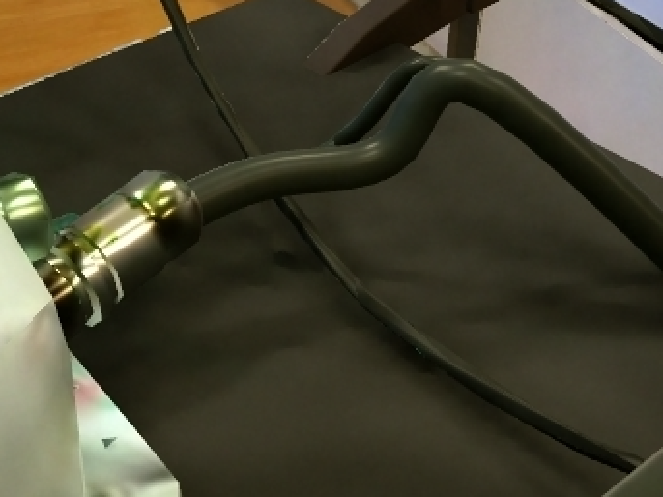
Identify the one closer to the camera: the spot at pixel [631, 41] or the spot at pixel [12, 252].

spot at pixel [12, 252]

Identify the one closer to the camera: the spot at pixel [246, 401] or the spot at pixel [625, 153].

spot at pixel [246, 401]

Identify the one closer to the camera: the spot at pixel [126, 368] or the spot at pixel [339, 60].

spot at pixel [126, 368]

